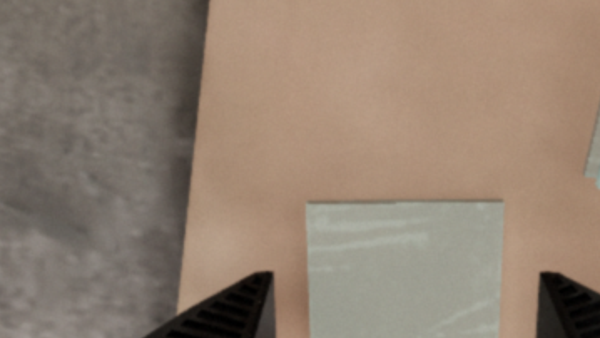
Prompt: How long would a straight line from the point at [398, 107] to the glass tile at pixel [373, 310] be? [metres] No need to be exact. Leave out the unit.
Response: 0.05

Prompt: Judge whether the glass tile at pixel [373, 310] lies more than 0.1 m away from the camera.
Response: yes

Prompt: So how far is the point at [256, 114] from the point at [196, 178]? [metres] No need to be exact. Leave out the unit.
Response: 0.02

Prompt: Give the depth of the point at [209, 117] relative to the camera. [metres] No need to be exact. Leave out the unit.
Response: 0.22

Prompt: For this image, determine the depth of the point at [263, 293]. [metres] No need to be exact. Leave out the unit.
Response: 0.20

